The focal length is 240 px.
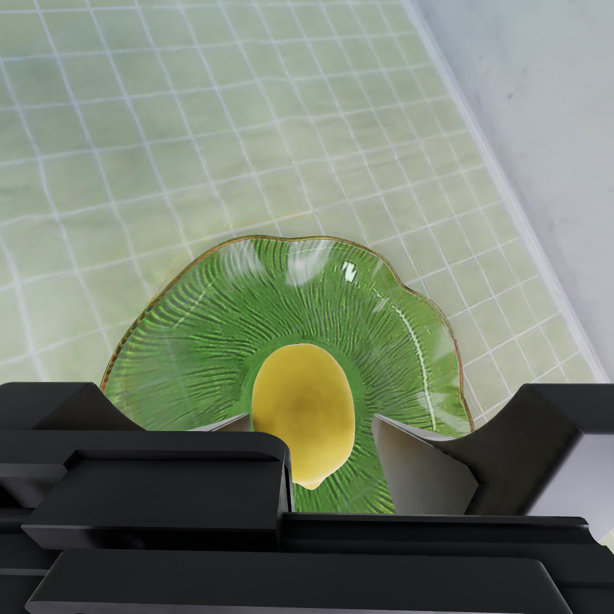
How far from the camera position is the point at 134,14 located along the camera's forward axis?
0.209m

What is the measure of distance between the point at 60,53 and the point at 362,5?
29.8 cm

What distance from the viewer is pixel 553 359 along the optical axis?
0.243 metres

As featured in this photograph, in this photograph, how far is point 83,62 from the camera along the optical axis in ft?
0.633

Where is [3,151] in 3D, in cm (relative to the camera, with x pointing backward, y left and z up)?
(-17.1, 21.4, 11.0)

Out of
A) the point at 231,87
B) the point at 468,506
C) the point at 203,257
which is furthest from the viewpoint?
the point at 231,87

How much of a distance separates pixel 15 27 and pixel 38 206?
0.150 metres

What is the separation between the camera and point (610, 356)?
24.7 centimetres

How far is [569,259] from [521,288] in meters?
0.057

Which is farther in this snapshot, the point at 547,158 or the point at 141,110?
the point at 547,158

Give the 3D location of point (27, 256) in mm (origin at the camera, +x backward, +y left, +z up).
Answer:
(-164, 189, 34)

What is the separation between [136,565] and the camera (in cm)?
2.3

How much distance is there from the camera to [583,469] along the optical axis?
0.132 feet

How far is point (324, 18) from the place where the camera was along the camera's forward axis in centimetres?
25.3

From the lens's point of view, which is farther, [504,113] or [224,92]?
[504,113]

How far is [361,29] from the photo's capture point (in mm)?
262

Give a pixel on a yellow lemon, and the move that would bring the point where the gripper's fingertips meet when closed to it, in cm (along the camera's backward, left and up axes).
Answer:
[303, 388], offset (2.4, 0.4, 2.7)

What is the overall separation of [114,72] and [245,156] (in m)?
0.120
